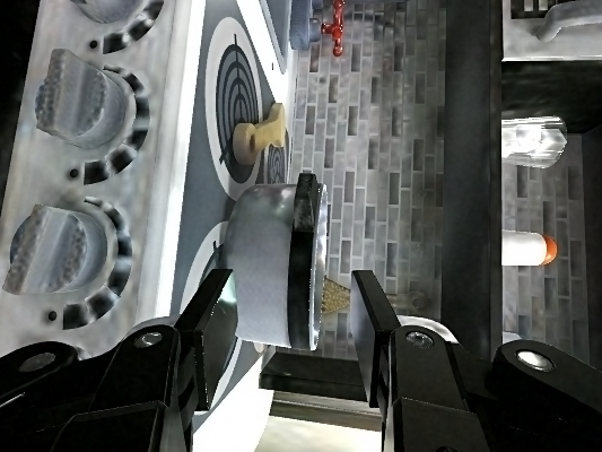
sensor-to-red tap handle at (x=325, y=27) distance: 37.6cm
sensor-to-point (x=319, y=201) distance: 19.8cm
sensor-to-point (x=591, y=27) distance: 27.5cm
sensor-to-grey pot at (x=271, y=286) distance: 18.2cm
